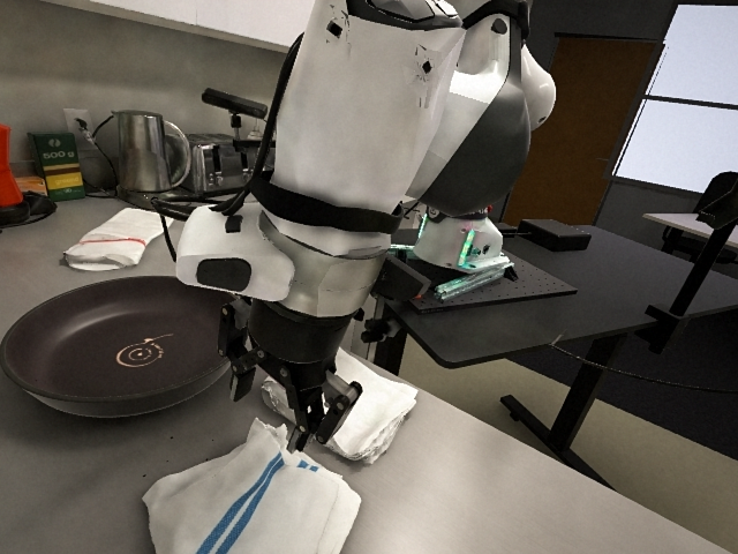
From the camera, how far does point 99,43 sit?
1104mm

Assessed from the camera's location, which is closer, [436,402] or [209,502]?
[209,502]

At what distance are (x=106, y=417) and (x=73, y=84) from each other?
3.546ft

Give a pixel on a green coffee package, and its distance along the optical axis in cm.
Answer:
[50, 156], 104.0 cm

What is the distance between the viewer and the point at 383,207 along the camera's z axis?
0.722ft

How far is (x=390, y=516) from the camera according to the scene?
0.43 metres

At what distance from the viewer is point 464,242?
0.82m

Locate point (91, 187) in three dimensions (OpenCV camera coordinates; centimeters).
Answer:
(-86.8, -27.9, 119.7)

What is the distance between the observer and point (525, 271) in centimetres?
101.8

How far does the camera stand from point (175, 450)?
45.3 centimetres

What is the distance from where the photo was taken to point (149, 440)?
0.46m

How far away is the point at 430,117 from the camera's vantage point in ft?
0.65

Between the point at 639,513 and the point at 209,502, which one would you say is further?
the point at 639,513

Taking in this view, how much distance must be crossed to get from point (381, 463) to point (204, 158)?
113.7cm

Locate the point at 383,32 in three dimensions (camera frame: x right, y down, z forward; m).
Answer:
(0.006, -0.105, 0.170)

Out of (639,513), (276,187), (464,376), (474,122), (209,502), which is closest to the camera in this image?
(276,187)

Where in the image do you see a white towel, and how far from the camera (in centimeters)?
[92,253], 82.0 centimeters

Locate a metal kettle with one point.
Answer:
(144, 157)

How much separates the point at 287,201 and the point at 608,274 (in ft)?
3.83

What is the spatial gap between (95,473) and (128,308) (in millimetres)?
324
